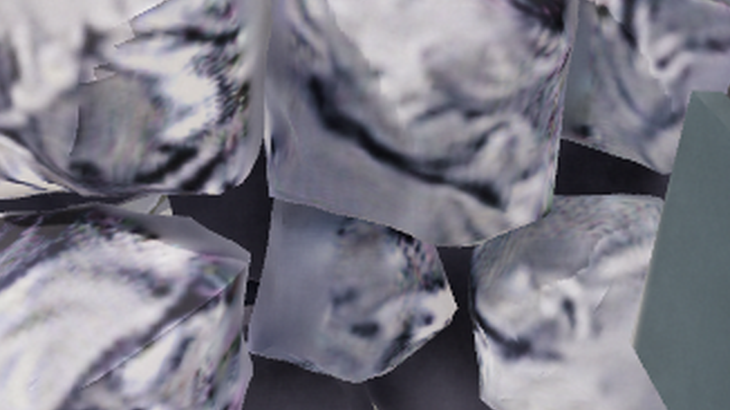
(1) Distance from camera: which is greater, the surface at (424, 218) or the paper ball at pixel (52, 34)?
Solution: the surface at (424, 218)
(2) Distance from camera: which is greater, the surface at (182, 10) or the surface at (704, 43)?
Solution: the surface at (704, 43)
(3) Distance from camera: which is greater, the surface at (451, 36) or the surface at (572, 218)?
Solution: the surface at (572, 218)
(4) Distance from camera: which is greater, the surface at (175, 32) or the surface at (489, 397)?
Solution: the surface at (489, 397)
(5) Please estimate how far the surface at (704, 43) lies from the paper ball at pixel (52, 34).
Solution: 8 centimeters
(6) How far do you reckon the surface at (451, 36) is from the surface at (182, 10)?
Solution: 3 centimeters
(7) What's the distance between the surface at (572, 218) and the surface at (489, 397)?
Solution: 3 centimeters
